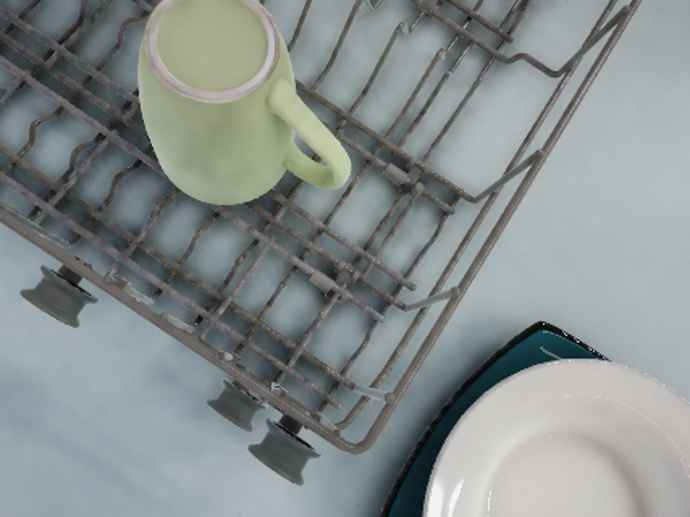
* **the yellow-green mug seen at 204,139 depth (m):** 0.25
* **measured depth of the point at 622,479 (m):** 0.33
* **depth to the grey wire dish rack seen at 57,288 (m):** 0.24
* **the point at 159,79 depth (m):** 0.23
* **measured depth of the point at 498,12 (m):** 0.40
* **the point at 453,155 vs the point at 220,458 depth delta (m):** 0.06
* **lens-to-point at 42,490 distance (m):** 0.30
